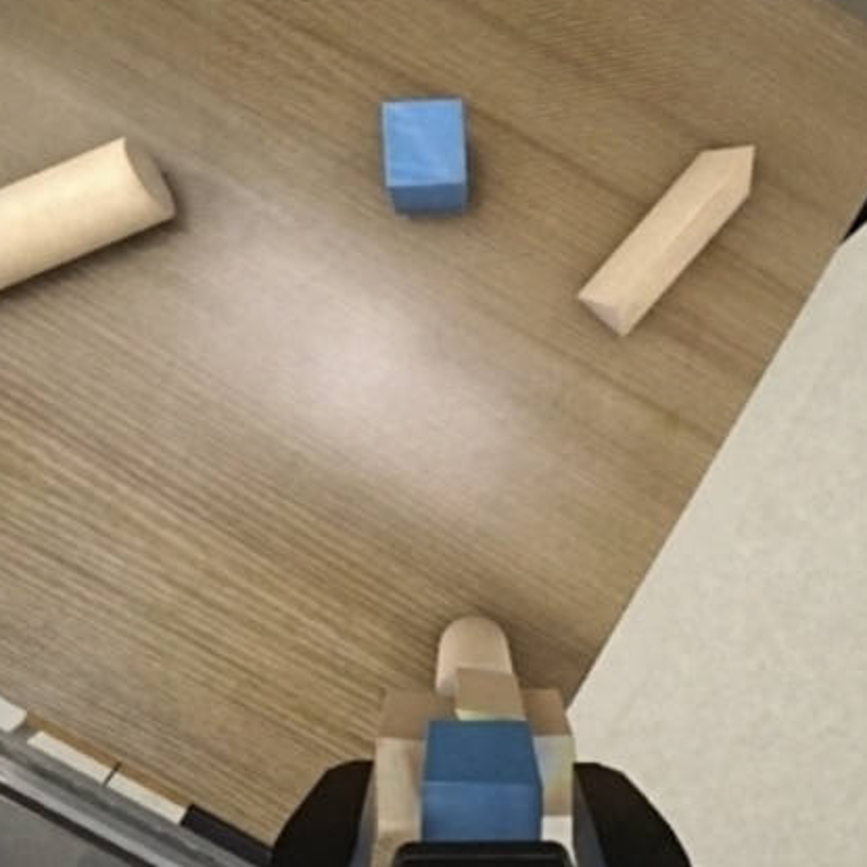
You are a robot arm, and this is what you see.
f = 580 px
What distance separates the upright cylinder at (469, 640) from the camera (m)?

0.224 m

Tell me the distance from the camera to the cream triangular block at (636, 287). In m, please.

0.224 m

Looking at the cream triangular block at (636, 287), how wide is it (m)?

0.026 m

